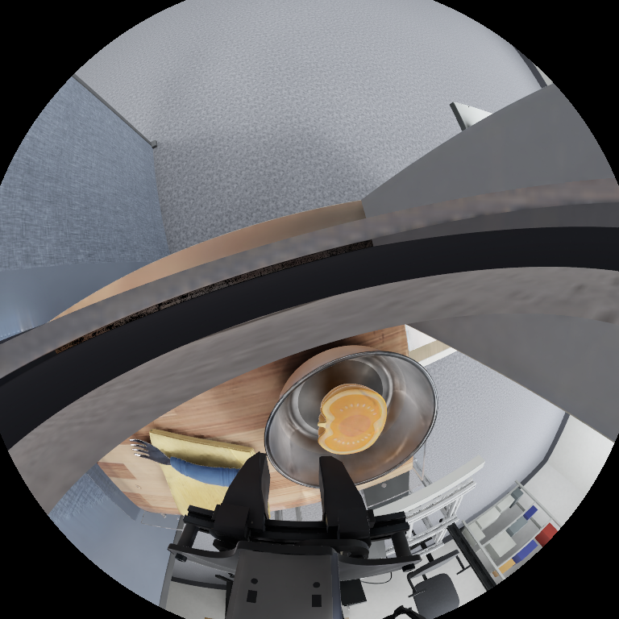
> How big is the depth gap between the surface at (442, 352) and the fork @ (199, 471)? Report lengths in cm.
17.3
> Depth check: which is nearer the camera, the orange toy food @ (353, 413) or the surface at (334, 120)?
orange toy food @ (353, 413)
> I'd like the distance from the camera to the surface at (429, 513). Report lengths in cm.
25.7
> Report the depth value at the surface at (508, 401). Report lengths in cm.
107.7
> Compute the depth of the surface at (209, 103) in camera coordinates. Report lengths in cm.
56.9
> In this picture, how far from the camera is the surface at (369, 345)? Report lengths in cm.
16.8
